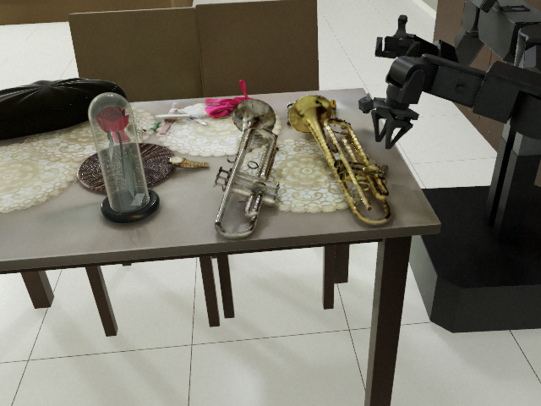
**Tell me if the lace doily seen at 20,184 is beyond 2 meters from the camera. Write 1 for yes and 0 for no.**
0

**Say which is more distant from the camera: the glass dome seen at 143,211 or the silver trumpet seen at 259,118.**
The silver trumpet

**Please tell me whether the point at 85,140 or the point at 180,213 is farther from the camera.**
The point at 85,140

